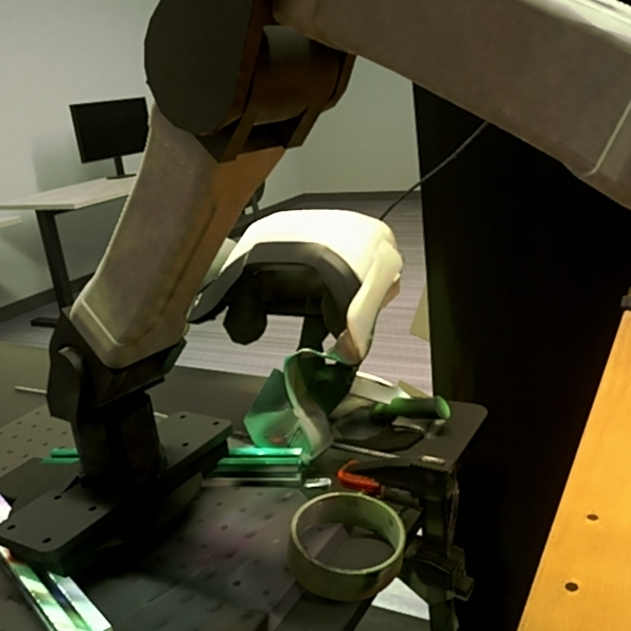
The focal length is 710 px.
Planning a pinch grasp on the wide open ring at pixel 330,584: how wide is it? Round it. 8 centimeters
